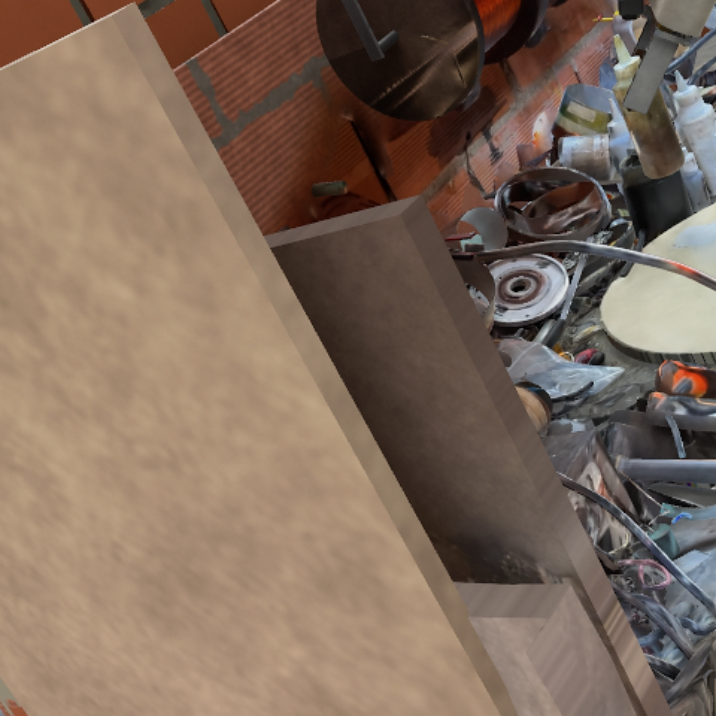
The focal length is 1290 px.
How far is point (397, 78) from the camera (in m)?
1.36
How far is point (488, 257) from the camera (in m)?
1.05
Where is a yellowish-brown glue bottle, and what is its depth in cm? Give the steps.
Pixel: (649, 139)
Opposite edges: (629, 134), (670, 118)
Apparent size = sqrt((670 - 629)^2 + (134 - 118)^2) = 44 px
True size: about 4.4 cm
Depth = focal length * true size / apparent size = 1290 * 4.4 / 44 = 129.0 cm
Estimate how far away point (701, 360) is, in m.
1.14
